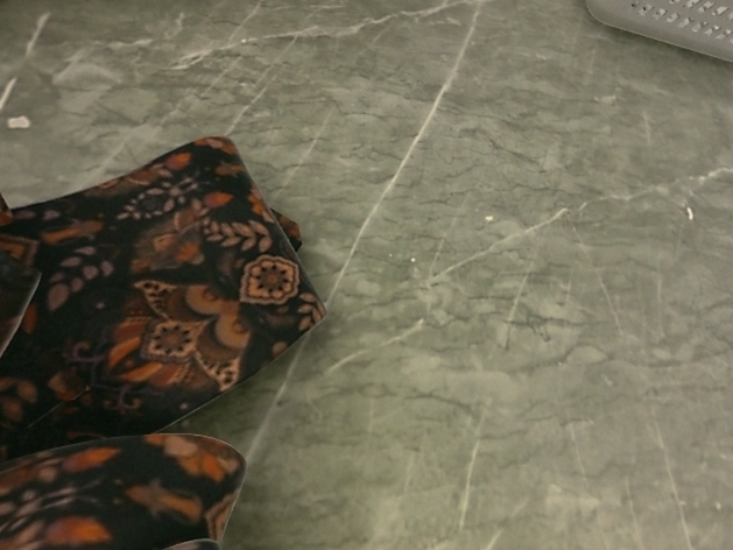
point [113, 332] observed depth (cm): 11.9
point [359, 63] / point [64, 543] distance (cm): 23.5
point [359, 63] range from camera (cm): 24.4
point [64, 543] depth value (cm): 7.0
